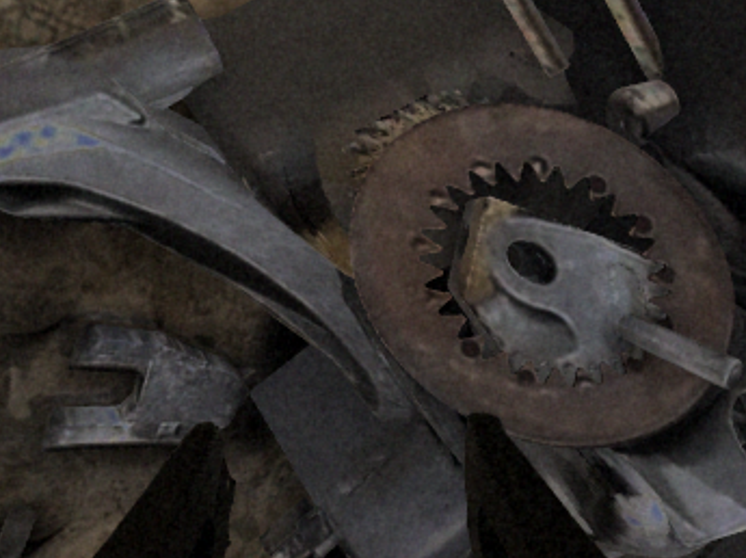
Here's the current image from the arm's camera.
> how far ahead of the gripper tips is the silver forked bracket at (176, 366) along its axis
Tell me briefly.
Roughly 153mm.
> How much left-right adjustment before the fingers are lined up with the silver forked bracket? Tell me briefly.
93mm to the left or so.
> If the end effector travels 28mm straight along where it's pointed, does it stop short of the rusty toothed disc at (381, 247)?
Yep.
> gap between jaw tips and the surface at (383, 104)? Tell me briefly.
The gap is 123mm.
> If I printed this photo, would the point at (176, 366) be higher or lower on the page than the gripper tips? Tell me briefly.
In the photo, the point at (176, 366) appears higher than the gripper tips.
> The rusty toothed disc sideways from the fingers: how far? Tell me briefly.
About 11mm to the right, I think.
